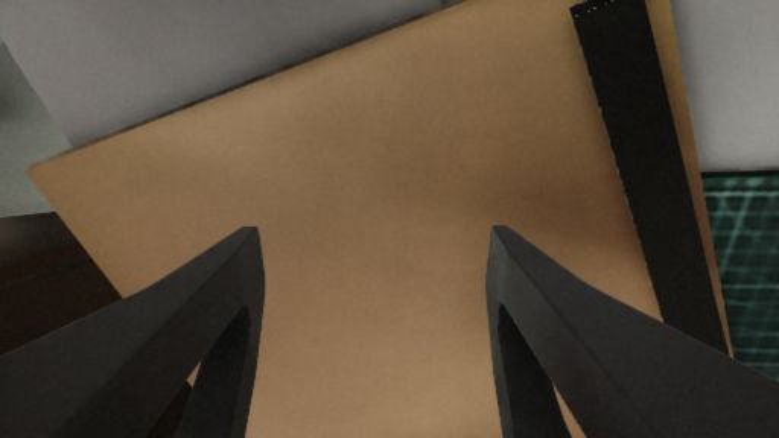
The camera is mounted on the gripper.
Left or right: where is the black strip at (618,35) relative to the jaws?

right

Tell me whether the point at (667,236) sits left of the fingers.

no

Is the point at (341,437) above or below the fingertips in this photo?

below

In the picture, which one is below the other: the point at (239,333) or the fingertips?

the point at (239,333)

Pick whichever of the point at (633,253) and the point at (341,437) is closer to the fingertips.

the point at (633,253)

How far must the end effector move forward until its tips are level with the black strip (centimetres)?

13.4 centimeters

